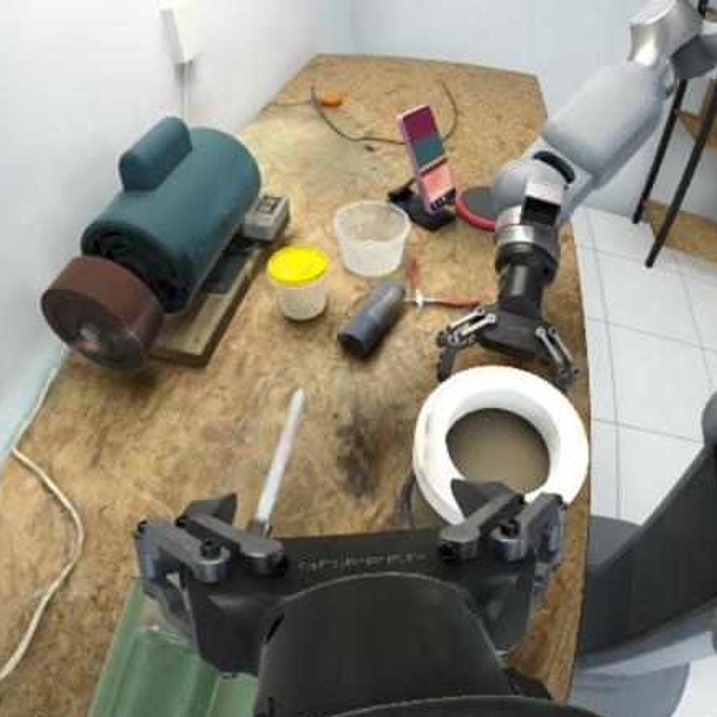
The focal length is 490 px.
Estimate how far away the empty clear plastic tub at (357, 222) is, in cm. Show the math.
Physical span ≈ 9.3 cm
Opposite edges: (337, 238), (405, 238)
Span in the image = 405 - 337 = 68 px
Distance from the camera = focal length * physical span / span in the image = 490 * 9.3 / 68 = 67.0 cm
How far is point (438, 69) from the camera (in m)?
1.185
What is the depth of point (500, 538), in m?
0.113
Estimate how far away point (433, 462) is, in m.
0.284
